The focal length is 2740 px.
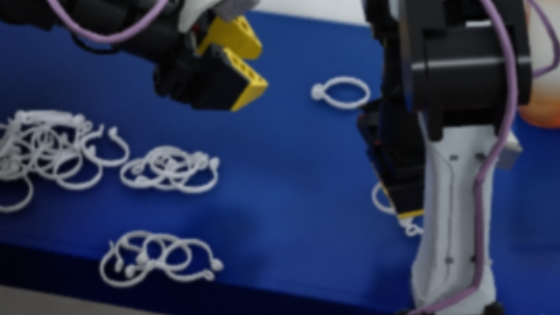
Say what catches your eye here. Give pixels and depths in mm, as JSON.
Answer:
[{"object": "open white curtain ring", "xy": [0, 154], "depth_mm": 2567}]

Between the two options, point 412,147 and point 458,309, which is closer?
point 458,309

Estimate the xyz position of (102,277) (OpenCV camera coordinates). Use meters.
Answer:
(-0.159, 0.108, 2.465)

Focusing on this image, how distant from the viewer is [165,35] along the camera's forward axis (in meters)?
2.462

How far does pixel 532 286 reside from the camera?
2458mm

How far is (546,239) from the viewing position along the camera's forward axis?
8.221ft

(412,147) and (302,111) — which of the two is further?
(302,111)

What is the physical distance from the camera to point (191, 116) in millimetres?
2643

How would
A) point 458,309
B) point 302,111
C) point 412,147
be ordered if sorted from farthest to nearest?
point 302,111 > point 412,147 > point 458,309

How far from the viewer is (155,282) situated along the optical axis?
2.486 metres

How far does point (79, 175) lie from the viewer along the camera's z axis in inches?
101.41

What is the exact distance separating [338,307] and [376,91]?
0.302m

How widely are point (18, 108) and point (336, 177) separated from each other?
12.72 inches

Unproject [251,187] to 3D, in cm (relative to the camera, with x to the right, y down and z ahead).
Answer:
(-2.7, 2.8, 256.3)

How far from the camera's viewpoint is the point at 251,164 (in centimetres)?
258.8

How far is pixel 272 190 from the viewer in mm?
2559

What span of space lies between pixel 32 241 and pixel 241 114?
0.263 metres

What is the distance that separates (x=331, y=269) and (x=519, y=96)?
45.0 centimetres
